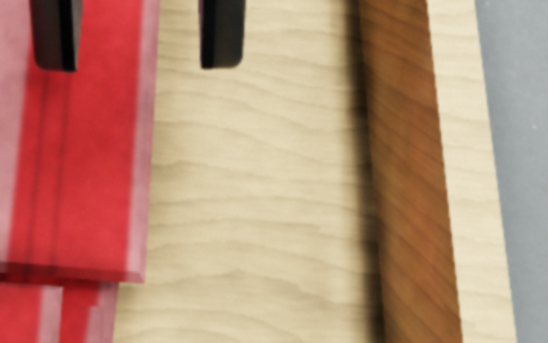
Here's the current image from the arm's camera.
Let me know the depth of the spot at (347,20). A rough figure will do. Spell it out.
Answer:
twenty-three centimetres
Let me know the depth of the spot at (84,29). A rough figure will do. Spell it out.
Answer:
twenty-one centimetres
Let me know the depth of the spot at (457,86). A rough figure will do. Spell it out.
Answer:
nineteen centimetres
